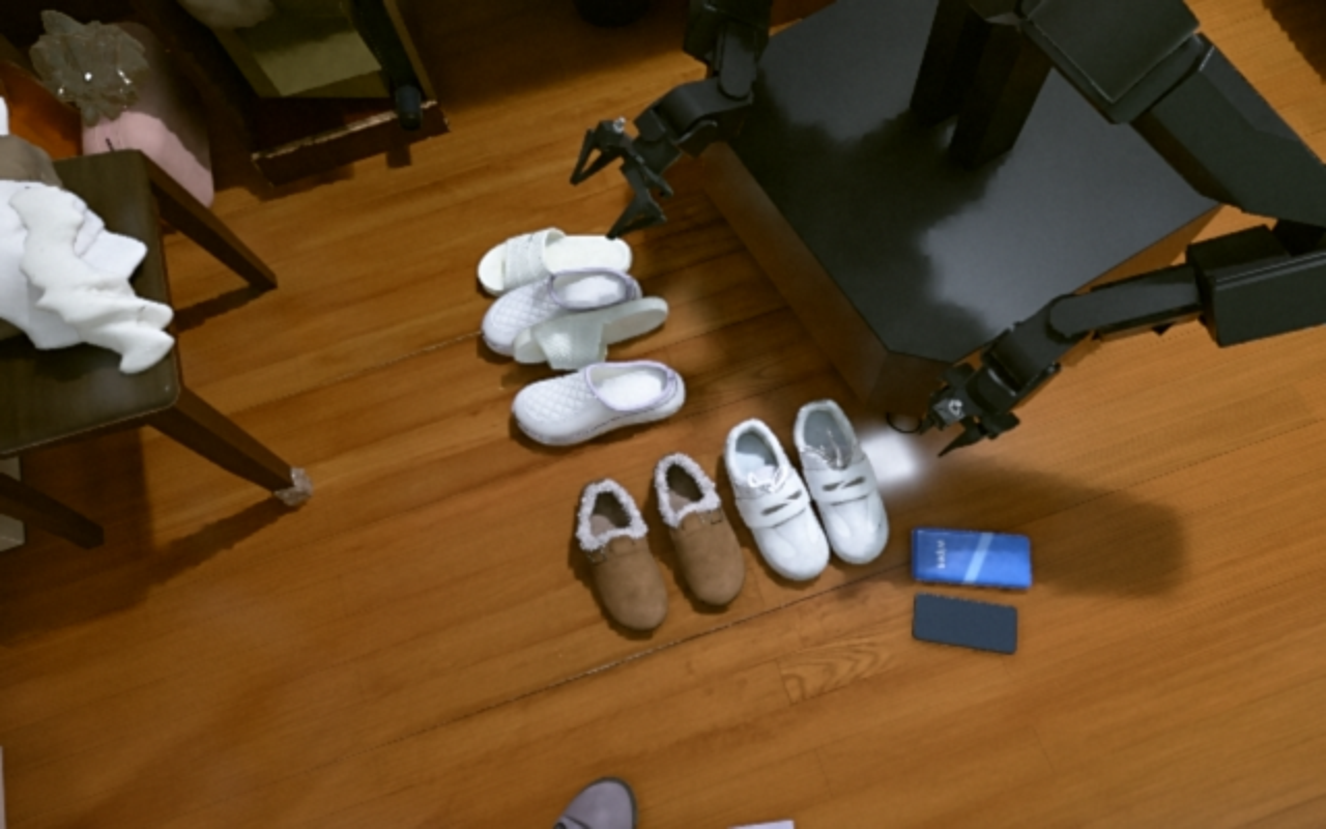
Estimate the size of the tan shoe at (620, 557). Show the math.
Physical size ≈ 23.6 cm
Edge pixels: (591, 481), (649, 631)
Size in the image = √((649 - 591)² + (631 - 481)²) = 161 px
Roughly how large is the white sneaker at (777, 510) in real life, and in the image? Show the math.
Physical size ≈ 24.9 cm
Edge pixels: (736, 427), (811, 578)
Size in the image = √((811 - 736)² + (578 - 427)²) = 169 px
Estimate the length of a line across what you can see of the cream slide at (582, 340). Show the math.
Physical size ≈ 25.5 cm
Edge pixels: (513, 356), (662, 322)
Size in the image = √((662 - 513)² + (356 - 322)²) = 153 px
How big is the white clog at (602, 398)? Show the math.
Physical size ≈ 26.5 cm
Edge pixels: (518, 423), (679, 376)
Size in the image = √((679 - 518)² + (423 - 376)²) = 168 px
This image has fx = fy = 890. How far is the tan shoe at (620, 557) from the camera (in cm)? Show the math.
Distance = focal length · physical size / size in the image = 890 · 23.6 / 161 = 130.5 cm
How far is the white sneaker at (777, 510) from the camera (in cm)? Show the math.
Distance = focal length · physical size / size in the image = 890 · 24.9 / 169 = 131.1 cm
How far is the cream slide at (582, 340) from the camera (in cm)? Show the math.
Distance = focal length · physical size / size in the image = 890 · 25.5 / 153 = 148.3 cm
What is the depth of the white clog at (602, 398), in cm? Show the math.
Distance = focal length · physical size / size in the image = 890 · 26.5 / 168 = 140.4 cm
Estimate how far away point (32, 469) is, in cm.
149.1
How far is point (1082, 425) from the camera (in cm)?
140.1
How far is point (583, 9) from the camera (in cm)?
171.4
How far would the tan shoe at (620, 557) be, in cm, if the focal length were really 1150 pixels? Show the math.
Distance = focal length · physical size / size in the image = 1150 · 23.6 / 161 = 168.6 cm
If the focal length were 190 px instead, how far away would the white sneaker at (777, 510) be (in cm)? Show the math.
Distance = focal length · physical size / size in the image = 190 · 24.9 / 169 = 28.0 cm
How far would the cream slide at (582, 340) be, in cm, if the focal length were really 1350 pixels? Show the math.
Distance = focal length · physical size / size in the image = 1350 · 25.5 / 153 = 225.0 cm
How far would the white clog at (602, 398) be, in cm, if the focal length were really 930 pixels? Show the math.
Distance = focal length · physical size / size in the image = 930 · 26.5 / 168 = 146.7 cm
